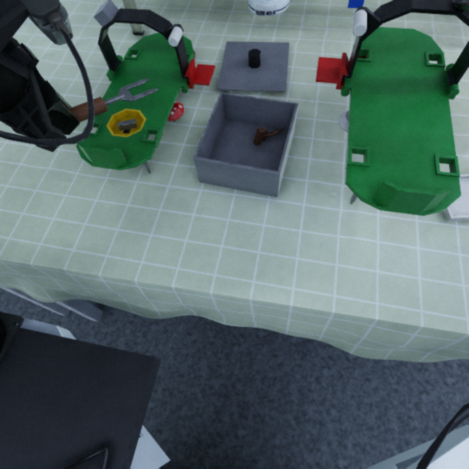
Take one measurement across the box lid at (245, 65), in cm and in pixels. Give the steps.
Actual size ≈ 11.1 cm
Edges: (222, 65), (287, 67)
Size in pixels = √((287 − 222)² + (67 − 65)²) = 65 px
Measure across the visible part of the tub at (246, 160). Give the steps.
Actual size ≈ 13.5 cm
Edges: (235, 189), (252, 96)
Size in pixels = √((252 − 235)² + (189 − 96)²) = 95 px
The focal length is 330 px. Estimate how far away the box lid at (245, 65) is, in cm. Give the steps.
Distance from the camera = focal length × actual size ÷ size in pixels = 330 × 11.1 ÷ 65 = 56.4 cm
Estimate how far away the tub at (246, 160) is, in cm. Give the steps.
Distance from the camera = focal length × actual size ÷ size in pixels = 330 × 13.5 ÷ 95 = 46.9 cm
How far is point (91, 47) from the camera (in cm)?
61.9
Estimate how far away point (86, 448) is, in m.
0.305
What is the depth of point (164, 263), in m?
0.406
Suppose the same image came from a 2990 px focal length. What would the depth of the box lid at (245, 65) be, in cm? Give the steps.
Distance from the camera = focal length × actual size ÷ size in pixels = 2990 × 11.1 ÷ 65 = 510.6 cm
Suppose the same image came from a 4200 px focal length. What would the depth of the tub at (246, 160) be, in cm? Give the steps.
Distance from the camera = focal length × actual size ÷ size in pixels = 4200 × 13.5 ÷ 95 = 596.8 cm
